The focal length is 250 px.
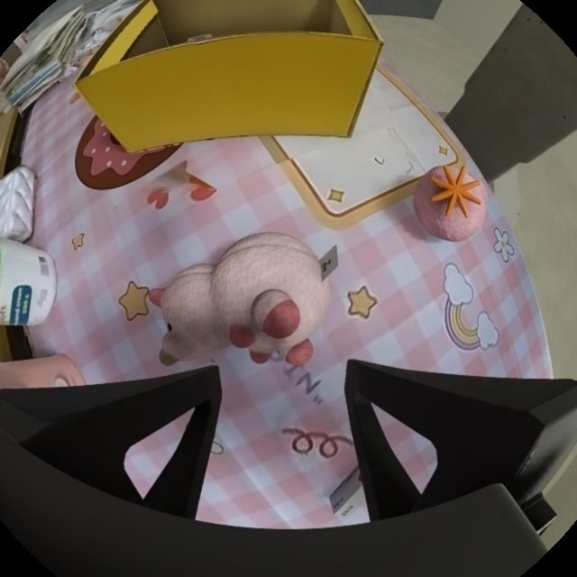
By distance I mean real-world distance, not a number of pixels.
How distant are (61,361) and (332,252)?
10.57 inches

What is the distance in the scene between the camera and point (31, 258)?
6.34 inches

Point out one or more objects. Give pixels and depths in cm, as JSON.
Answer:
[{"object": "small pink plush toy", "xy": [453, 201], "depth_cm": 14.5}, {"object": "pink plush pig", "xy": [276, 298], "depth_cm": 12.2}, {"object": "white jar", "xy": [39, 286], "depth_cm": 16.9}]

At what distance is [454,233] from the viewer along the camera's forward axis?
17.0cm

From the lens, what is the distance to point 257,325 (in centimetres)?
12.4

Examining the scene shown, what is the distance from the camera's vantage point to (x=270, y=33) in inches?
4.15

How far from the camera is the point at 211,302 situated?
0.467 ft

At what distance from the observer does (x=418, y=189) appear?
0.593ft

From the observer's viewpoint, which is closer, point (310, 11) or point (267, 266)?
point (267, 266)

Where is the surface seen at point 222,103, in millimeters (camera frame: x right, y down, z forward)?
(-56, -155, 170)

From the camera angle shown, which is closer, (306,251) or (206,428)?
(206,428)

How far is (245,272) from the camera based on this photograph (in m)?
0.130

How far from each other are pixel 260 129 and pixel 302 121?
1.62 inches

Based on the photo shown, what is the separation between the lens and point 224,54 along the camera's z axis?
4.71 inches

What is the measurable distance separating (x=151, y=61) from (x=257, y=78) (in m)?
0.083

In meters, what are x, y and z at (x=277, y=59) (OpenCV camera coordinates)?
(-0.008, -0.161, 0.129)

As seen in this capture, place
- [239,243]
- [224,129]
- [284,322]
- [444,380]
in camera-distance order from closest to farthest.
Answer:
[444,380] → [284,322] → [239,243] → [224,129]

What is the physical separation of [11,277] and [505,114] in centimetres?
68.6
